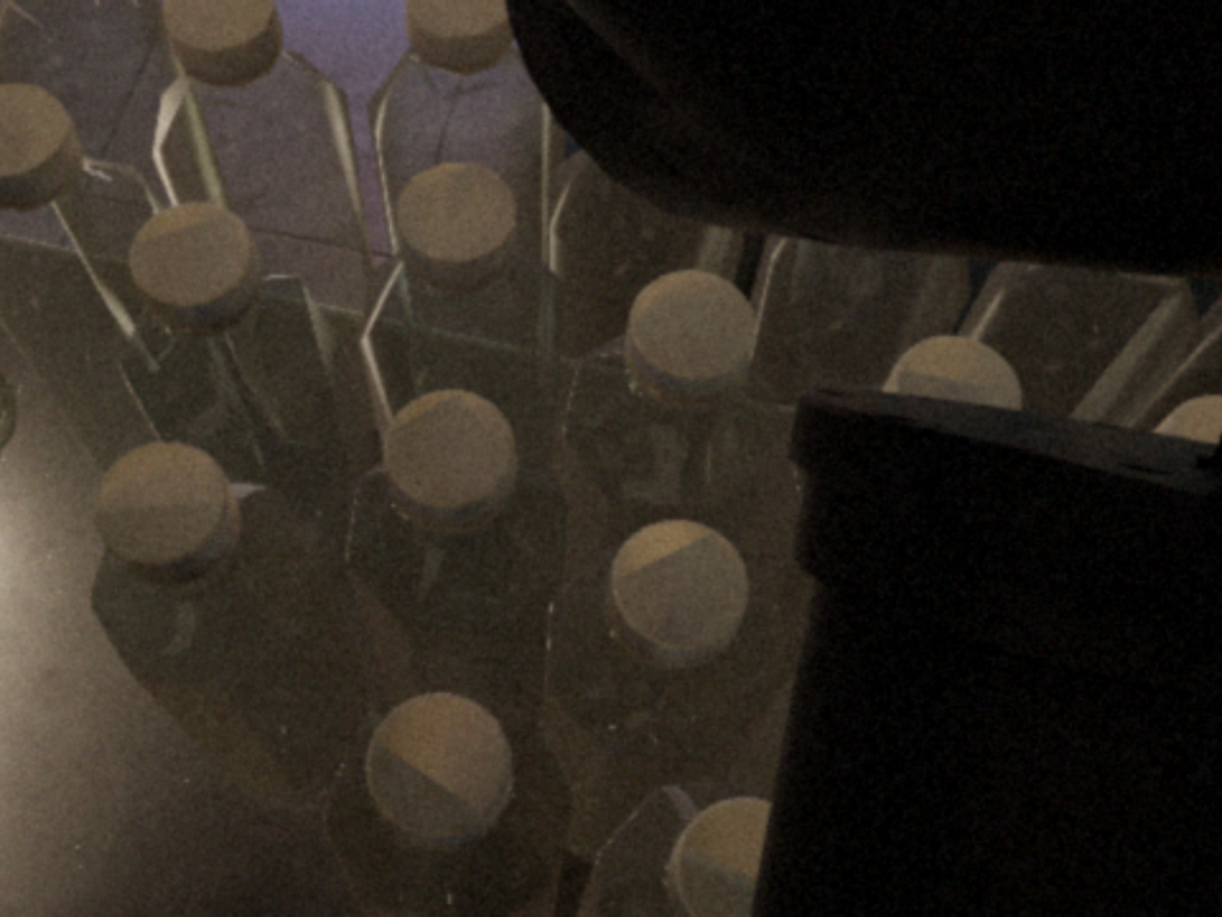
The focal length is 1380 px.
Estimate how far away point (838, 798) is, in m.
0.173
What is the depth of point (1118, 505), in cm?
13.6
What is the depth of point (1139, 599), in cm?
14.7
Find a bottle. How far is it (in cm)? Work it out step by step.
Pixel: (255, 717)
Edges: (164, 707), (338, 603)
Size in pixels = √((338 − 164)² + (707 − 603)²) = 203 px
Physical size ≈ 5.2 cm
Depth = focal length × physical size / size in pixels = 1380 × 5.2 / 203 = 35.3 cm
